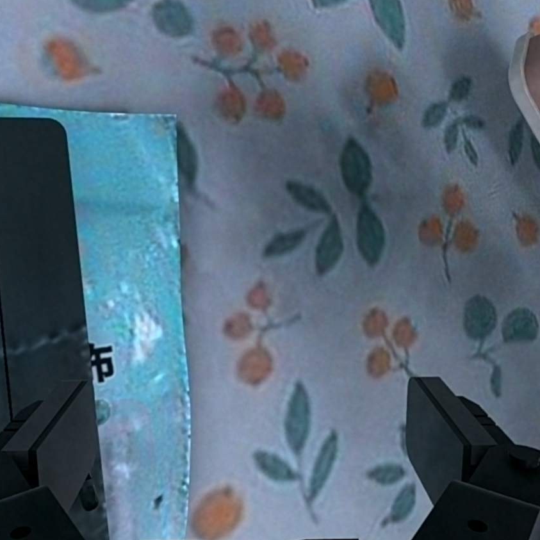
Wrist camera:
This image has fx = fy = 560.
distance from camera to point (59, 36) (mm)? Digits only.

263

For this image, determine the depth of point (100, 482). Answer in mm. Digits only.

228

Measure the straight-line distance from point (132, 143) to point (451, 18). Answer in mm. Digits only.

244

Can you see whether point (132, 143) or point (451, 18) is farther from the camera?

point (451, 18)

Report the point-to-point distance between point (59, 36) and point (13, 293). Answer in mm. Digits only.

129

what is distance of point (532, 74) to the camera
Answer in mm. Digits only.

269

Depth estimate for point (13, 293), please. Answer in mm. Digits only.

216

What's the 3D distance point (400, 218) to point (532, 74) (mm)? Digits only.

112

